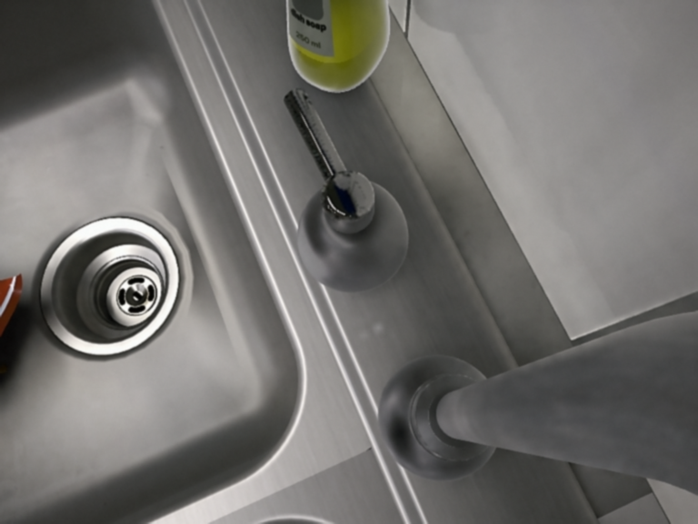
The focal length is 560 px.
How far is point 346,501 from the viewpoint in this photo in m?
0.276

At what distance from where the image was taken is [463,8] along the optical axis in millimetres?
247

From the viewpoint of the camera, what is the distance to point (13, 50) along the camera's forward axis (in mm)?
418

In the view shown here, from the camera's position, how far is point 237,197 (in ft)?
1.058

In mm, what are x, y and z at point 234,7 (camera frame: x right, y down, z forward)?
(-71, -157, 347)

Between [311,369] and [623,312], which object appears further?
[311,369]

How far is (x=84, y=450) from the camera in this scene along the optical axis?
16.07 inches

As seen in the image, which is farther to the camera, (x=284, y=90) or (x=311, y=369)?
(x=284, y=90)

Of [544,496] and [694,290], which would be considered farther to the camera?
[544,496]

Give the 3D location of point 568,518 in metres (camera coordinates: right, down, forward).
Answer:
(0.103, 0.120, 0.262)

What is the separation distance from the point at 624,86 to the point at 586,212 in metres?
0.062

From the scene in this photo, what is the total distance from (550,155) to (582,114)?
3.4 cm

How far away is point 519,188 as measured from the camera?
26.8 centimetres

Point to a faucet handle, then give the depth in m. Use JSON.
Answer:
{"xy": [350, 212], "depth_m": 0.237}

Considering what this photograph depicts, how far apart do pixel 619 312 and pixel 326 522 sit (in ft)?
0.552

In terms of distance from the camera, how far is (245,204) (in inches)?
12.63

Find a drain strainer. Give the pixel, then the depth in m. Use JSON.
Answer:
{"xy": [141, 287], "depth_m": 0.500}

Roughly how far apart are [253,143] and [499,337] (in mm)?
176

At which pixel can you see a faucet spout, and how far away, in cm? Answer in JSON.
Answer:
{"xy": [622, 380], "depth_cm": 5.5}

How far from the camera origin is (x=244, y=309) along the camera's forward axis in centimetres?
42.6
